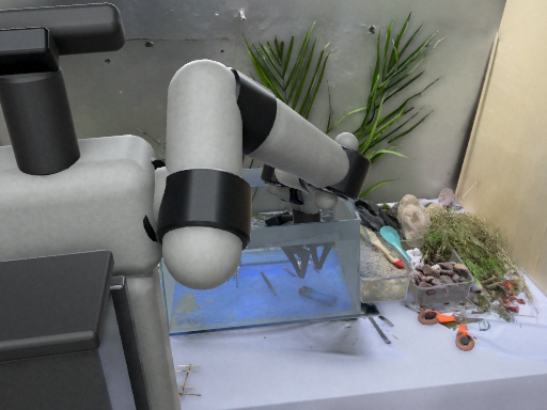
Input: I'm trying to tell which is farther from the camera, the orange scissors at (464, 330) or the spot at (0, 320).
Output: orange scissors at (464, 330)
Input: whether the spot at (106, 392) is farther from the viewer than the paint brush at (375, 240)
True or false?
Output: False
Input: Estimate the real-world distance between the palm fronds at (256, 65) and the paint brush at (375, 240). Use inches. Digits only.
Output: 19.2
